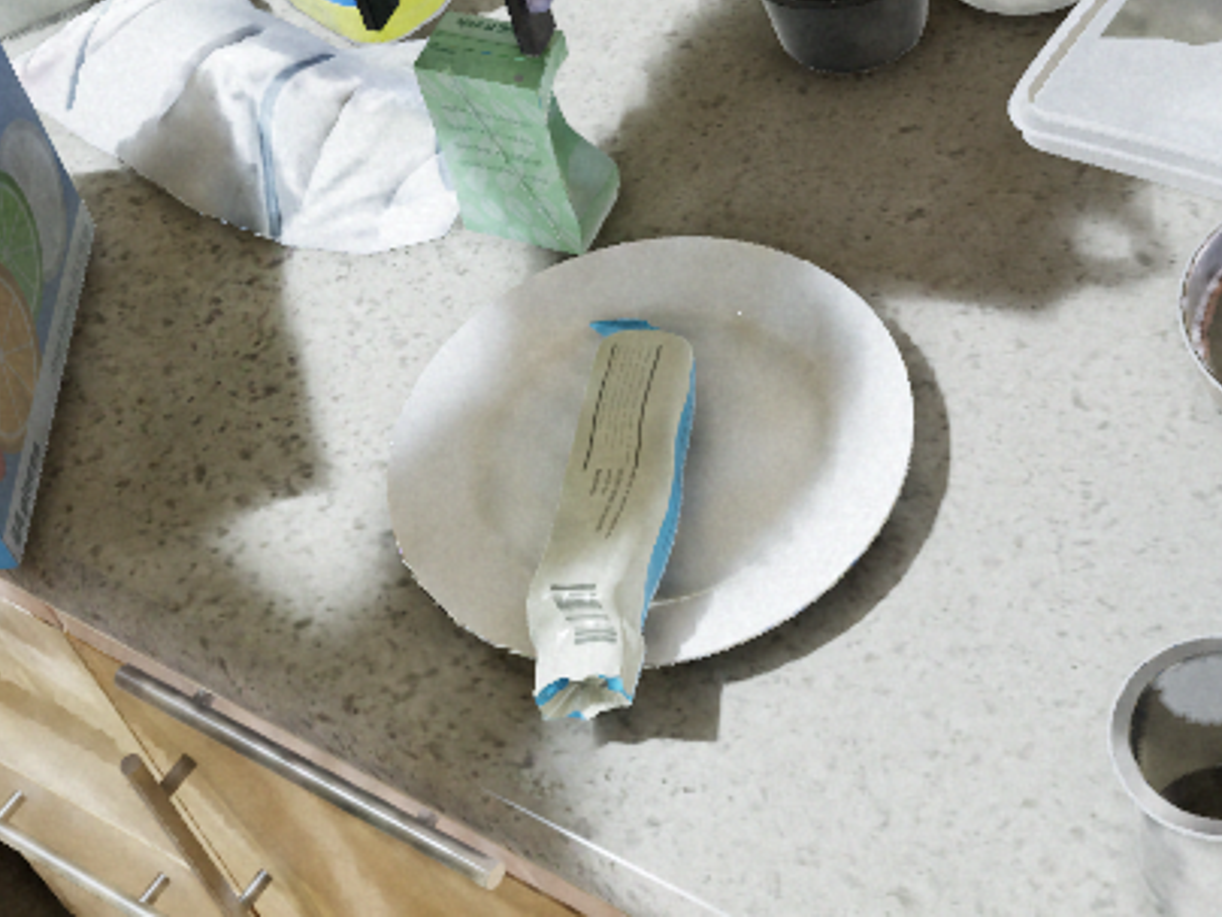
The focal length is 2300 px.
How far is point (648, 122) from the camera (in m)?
1.120
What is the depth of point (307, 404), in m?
1.026
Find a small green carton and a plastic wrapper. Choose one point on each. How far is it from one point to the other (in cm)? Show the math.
Small green carton: pixel (488, 95), depth ≈ 100.1 cm
Plastic wrapper: pixel (624, 449), depth ≈ 93.2 cm
Offset across the image ≈ 16.1 cm
Depth offset = 100.1 - 93.2 = 6.9 cm
Distance = √(offset across the image² + depth offset²) = √(16.1² + 6.9²) = 17.5 cm
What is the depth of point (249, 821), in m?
1.229
